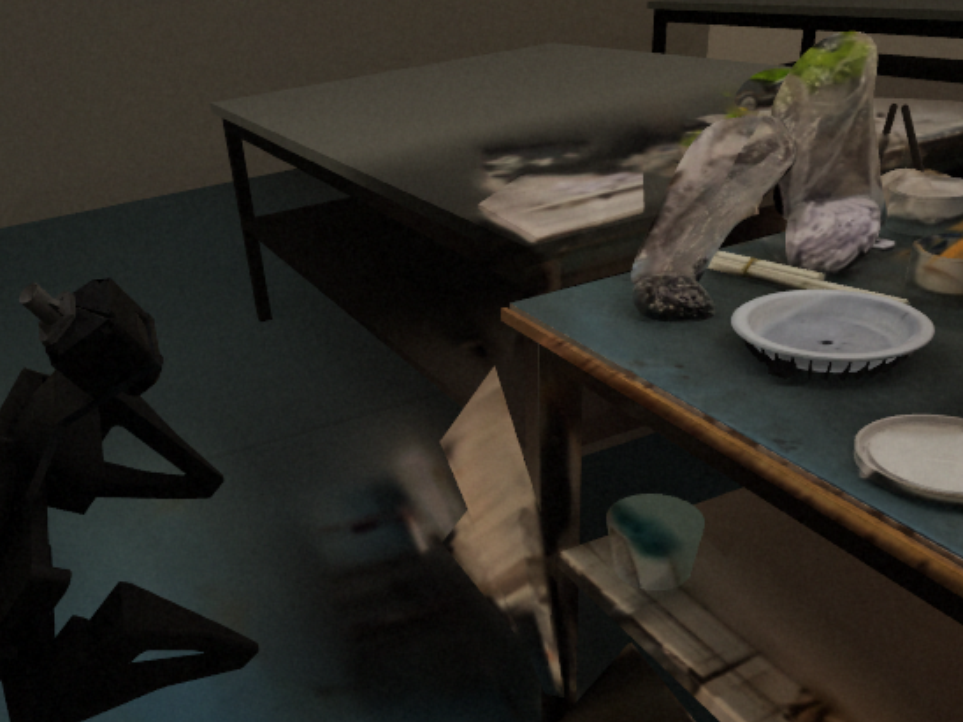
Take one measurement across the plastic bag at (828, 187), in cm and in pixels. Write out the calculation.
Physical size ≈ 25.3 cm
Opposite edges: (820, 40), (834, 272)
Size in the image = √((834 − 820)² + (272 − 40)²) = 232 px
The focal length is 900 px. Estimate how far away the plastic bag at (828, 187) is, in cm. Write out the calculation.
Distance from the camera = focal length × physical size ÷ size in the image = 900 × 25.3 ÷ 232 = 98.1 cm
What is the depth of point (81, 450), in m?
0.33
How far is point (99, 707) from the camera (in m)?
0.33
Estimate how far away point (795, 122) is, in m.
1.00
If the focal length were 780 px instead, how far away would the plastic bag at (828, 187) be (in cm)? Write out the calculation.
Distance from the camera = focal length × physical size ÷ size in the image = 780 × 25.3 ÷ 232 = 85.1 cm
